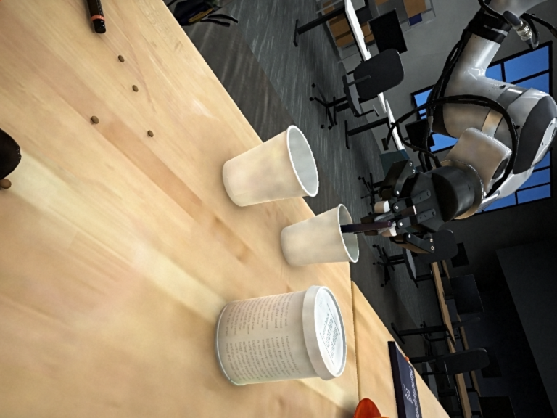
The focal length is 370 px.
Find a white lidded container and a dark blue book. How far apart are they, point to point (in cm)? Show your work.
White lidded container: at (280, 348), depth ~ 29.9 cm
Dark blue book: at (412, 410), depth ~ 89.7 cm
Gap in the image plane ~ 49.7 cm
Depth gap = 89.7 - 29.9 = 59.8 cm
Distance = sqrt(gap in the image plane**2 + depth gap**2) = sqrt(49.7**2 + 59.8**2) = 77.8 cm
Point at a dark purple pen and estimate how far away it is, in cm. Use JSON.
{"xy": [356, 228], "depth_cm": 45.4}
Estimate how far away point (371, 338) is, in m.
0.79
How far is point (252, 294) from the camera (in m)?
0.40
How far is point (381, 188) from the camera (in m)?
0.47
